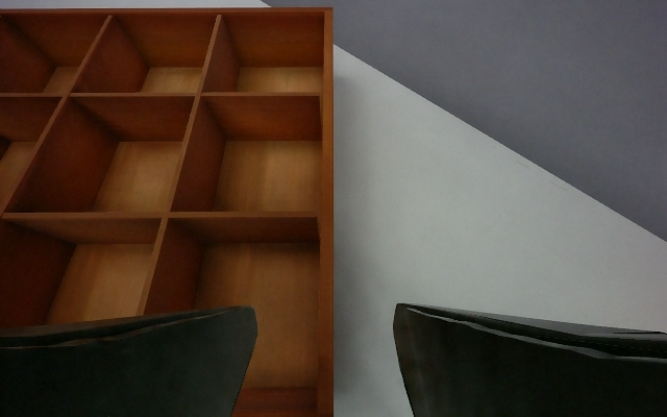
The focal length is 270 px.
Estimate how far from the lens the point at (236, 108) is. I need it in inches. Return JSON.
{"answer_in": 7.1}

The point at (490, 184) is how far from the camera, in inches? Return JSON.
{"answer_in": 8.2}

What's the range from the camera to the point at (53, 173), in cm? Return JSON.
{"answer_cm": 16.0}

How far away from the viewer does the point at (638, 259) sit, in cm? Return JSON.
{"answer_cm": 18.5}

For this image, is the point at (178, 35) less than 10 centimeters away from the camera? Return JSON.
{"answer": false}

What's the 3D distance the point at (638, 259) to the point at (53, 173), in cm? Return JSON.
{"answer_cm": 38.3}

